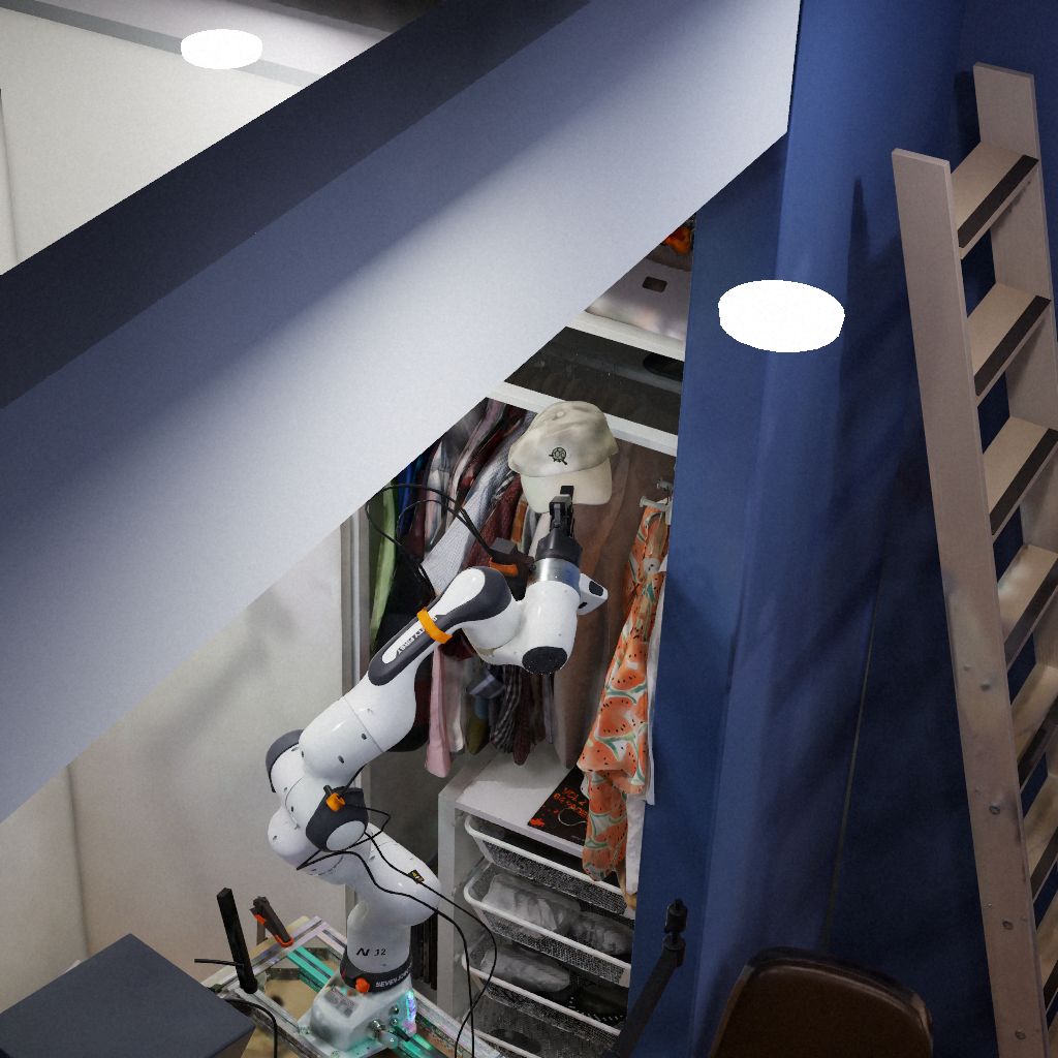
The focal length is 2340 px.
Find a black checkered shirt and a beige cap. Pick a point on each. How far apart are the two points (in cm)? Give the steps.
Black checkered shirt: at (507, 720), depth ≈ 463.0 cm
Beige cap: at (547, 464), depth ≈ 391.9 cm
Difference in the image plane ≈ 49.3 cm
Depth difference = 463.0 − 391.9 = 71.1 cm
Straight-line distance = √(difference in the image plane² + depth difference²) = √(49.3² + 71.1²) = 86.5 cm
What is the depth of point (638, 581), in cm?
419.0
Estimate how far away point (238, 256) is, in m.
2.184
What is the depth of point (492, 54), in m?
2.514
